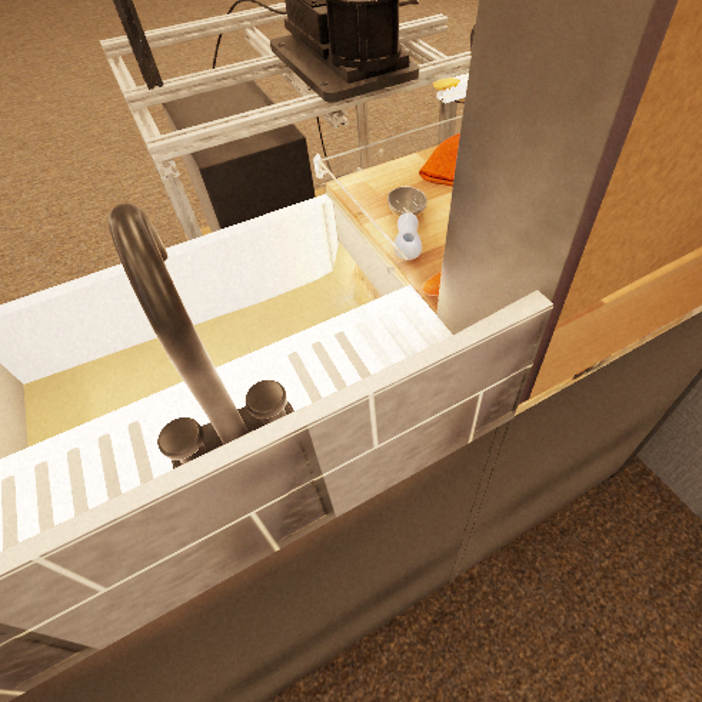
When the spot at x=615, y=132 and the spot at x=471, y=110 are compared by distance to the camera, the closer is the spot at x=615, y=132.
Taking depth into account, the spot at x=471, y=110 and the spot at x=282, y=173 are 22 inches apart.
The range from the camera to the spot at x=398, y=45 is 22 inches.
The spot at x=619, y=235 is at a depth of 11 inches.
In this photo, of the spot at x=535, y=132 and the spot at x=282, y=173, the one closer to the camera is the spot at x=535, y=132.
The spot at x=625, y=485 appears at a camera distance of 31 inches.
